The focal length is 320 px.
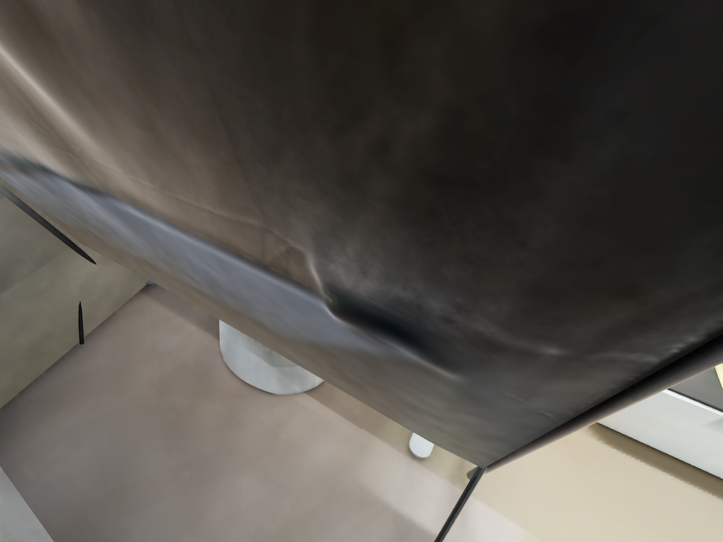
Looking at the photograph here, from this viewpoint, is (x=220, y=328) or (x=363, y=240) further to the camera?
(x=220, y=328)

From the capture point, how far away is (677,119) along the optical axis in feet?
0.401

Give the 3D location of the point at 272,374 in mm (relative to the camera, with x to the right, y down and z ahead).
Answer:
(-320, 371, 1159)

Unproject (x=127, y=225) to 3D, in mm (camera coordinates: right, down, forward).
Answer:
(-493, -96, 679)

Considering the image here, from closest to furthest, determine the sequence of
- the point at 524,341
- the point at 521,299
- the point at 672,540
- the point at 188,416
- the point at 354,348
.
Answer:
1. the point at 521,299
2. the point at 524,341
3. the point at 354,348
4. the point at 672,540
5. the point at 188,416

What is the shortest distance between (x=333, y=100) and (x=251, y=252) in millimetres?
265

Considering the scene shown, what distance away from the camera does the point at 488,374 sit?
1.016ft

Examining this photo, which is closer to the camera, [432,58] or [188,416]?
[432,58]

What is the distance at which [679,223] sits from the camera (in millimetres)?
150

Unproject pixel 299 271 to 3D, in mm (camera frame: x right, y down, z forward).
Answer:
(-73, 0, 378)

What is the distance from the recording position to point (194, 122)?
0.903 feet

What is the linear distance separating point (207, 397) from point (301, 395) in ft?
1.191

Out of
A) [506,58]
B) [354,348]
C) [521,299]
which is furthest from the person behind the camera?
[354,348]

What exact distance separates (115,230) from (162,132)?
0.650 metres

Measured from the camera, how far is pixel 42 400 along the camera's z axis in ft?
4.174

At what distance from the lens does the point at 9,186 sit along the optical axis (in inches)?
41.53

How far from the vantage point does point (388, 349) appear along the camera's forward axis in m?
0.409

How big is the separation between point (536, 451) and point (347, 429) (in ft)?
1.975

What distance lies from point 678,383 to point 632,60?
0.252 metres

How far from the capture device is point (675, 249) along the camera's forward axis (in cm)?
16.0

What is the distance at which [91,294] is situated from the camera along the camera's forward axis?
54.17 inches

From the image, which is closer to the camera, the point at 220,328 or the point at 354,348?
the point at 354,348

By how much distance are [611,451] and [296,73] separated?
1313 millimetres
